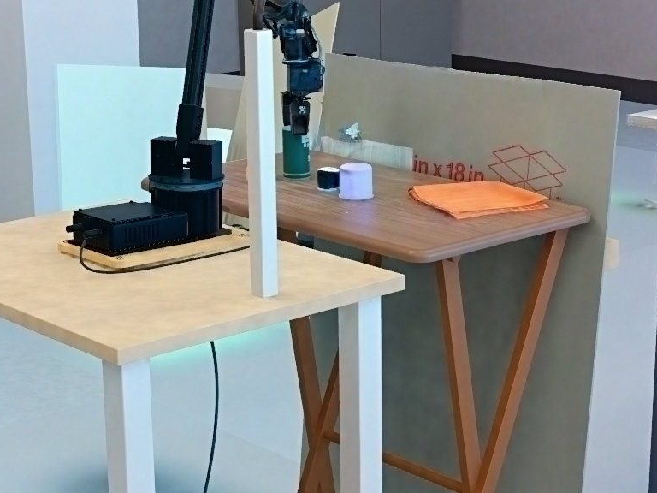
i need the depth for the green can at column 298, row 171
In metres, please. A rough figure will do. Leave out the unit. 2.5
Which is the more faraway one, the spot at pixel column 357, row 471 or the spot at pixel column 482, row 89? spot at pixel column 482, row 89
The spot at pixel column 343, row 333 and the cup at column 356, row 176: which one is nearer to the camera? spot at pixel column 343, row 333
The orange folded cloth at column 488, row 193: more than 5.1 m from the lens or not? nope
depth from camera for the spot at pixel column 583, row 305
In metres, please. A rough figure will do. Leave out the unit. 2.3
